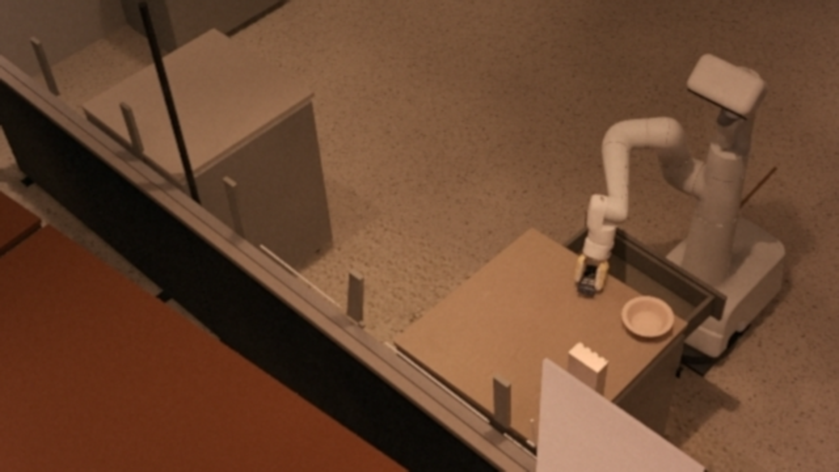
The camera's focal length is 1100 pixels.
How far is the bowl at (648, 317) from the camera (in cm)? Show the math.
True size ≈ 15.6 cm
Opposite edges: (623, 315), (673, 315)
Size in the image = 673 - 623 = 50 px
Distance = focal length * true size / size in the image = 1100 * 15.6 / 50 = 343.2 cm
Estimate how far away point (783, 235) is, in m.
4.89
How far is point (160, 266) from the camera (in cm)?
463.9
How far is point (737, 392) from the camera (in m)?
4.33
